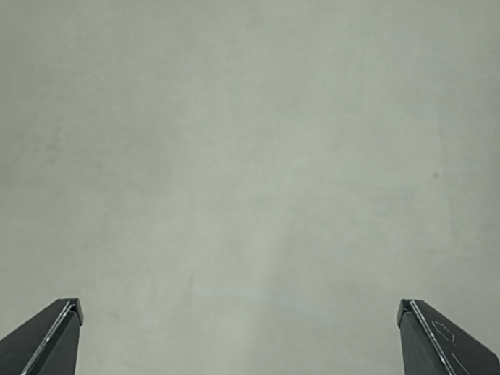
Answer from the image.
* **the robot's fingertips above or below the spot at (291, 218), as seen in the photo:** below
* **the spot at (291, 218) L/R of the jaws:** right
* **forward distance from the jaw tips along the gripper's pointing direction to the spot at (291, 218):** 0.082 meters
